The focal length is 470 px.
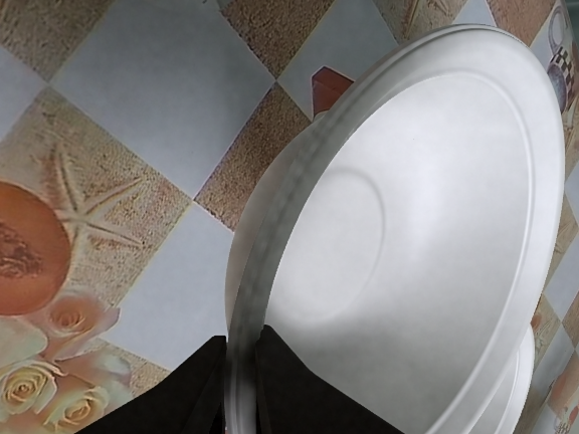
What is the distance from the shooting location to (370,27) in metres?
0.229

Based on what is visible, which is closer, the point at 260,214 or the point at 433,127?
the point at 260,214

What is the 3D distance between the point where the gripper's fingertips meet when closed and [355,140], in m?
0.081

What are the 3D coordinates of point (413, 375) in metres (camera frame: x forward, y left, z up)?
(0.175, -0.045, -0.058)

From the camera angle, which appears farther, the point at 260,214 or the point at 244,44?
the point at 244,44

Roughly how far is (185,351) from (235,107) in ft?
0.352

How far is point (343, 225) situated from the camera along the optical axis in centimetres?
15.9

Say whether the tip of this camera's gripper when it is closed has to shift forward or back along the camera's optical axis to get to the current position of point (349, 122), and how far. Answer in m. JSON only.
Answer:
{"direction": "back", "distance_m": 0.018}

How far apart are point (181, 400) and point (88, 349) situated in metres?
0.133

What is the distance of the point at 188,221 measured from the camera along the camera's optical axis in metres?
0.191

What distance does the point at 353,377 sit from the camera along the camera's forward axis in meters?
0.173

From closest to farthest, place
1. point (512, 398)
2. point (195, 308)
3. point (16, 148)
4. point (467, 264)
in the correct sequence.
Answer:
point (16, 148)
point (467, 264)
point (195, 308)
point (512, 398)

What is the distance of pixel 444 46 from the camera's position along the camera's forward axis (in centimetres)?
9.9

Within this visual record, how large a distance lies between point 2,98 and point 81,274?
0.065 m

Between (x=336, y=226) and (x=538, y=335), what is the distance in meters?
0.373

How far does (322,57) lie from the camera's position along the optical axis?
8.49 inches

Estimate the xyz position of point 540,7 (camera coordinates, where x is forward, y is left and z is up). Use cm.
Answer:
(31.8, -16.3, 13.7)

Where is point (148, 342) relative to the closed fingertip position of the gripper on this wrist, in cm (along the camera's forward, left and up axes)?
(8.8, 4.8, -2.1)

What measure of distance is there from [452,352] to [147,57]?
154 mm

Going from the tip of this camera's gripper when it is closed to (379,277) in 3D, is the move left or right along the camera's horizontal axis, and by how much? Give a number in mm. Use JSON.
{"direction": "right", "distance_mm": 45}

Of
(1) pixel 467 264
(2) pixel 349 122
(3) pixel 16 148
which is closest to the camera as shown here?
(2) pixel 349 122

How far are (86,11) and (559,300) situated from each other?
46.5cm

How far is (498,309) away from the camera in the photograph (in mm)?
176

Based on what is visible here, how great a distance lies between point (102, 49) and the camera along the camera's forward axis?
15.5cm

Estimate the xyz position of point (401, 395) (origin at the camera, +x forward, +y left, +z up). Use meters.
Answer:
(0.170, -0.040, -0.063)

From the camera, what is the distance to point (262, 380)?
0.064 m
